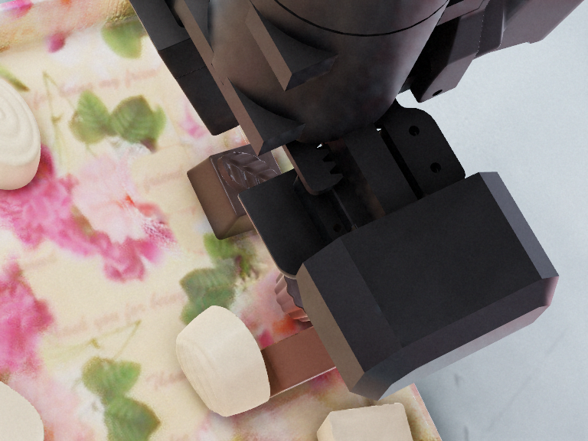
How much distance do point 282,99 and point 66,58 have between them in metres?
0.15

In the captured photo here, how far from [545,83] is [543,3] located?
0.644 feet

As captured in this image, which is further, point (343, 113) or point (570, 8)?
point (570, 8)

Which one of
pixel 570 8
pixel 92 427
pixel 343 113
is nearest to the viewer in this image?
pixel 343 113

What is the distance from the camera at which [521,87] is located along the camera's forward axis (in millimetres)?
684

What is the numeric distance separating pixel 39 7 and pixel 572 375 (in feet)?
0.73

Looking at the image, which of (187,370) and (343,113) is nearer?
(343,113)

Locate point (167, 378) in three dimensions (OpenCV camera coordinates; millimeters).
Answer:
(-39, 49, 574)

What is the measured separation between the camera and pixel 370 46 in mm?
443

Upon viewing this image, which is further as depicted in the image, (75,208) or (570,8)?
(75,208)

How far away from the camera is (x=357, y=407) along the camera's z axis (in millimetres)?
597

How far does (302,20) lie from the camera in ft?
1.43

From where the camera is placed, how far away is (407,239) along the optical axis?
48.1cm

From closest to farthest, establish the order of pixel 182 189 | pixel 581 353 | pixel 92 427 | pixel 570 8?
pixel 570 8 < pixel 92 427 < pixel 182 189 < pixel 581 353

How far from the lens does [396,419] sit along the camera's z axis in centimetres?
58.4

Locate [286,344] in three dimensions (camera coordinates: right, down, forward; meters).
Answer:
(-0.002, 0.038, 0.571)

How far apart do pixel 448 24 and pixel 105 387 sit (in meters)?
0.17

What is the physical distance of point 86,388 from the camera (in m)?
0.56

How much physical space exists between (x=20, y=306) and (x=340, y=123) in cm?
13.3

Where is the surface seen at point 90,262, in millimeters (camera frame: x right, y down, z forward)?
(-64, 13, 579)

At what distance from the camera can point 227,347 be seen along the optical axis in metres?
0.55

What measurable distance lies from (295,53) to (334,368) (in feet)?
0.59

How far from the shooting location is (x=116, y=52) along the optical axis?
61.3 centimetres
